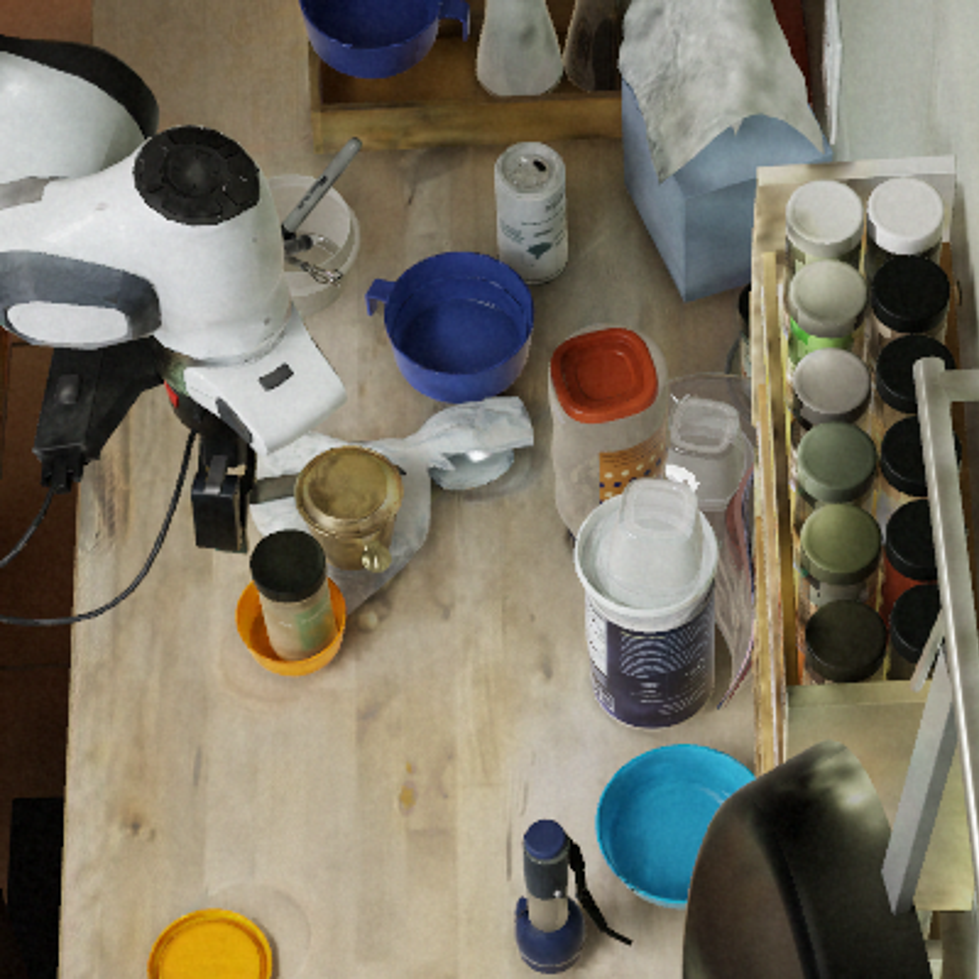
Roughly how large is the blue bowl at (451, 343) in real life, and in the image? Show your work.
Actual size ≈ 11.1 cm
Opposite edges: (429, 257), (489, 398)
Size in the image = √((489 - 429)² + (398 - 257)²) = 153 px
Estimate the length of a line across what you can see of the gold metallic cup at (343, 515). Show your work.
Actual size ≈ 8.7 cm
Opposite edges: (334, 567), (357, 445)
Size in the image = √((357 - 334)² + (567 - 445)²) = 124 px
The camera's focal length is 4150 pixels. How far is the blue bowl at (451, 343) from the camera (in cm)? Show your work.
Depth = focal length × actual size / size in the image = 4150 × 11.1 / 153 = 301.1 cm
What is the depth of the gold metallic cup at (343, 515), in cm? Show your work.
Depth = focal length × actual size / size in the image = 4150 × 8.7 / 124 = 291.2 cm
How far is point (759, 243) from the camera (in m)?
2.203
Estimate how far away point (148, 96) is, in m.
2.434
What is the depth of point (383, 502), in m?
2.807
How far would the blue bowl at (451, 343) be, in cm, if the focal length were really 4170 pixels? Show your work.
Depth = focal length × actual size / size in the image = 4170 × 11.1 / 153 = 302.5 cm
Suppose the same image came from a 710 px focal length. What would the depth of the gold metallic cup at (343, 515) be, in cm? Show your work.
Depth = focal length × actual size / size in the image = 710 × 8.7 / 124 = 49.8 cm
